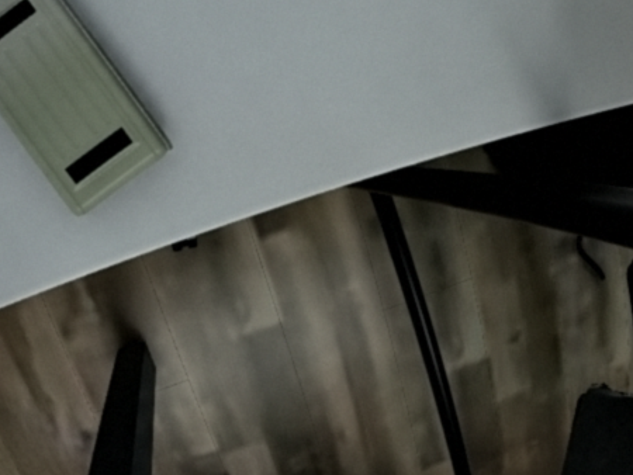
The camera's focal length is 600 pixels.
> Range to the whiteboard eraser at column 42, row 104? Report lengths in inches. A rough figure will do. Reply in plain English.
The camera is 9 inches from the whiteboard eraser at column 42, row 104.
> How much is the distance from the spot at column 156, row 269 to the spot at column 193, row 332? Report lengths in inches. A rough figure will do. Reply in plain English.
Roughly 5 inches in a straight line.
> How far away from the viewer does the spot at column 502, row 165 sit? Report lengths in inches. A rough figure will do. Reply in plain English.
Around 44 inches.
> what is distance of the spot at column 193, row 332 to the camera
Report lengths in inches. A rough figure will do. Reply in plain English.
Looks like 43 inches.
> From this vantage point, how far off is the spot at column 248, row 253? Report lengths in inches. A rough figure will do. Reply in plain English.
It's roughly 43 inches from the lens.
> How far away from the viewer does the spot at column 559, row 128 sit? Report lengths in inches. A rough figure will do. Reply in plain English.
About 39 inches.
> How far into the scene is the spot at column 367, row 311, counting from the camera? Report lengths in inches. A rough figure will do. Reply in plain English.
The depth is 46 inches.
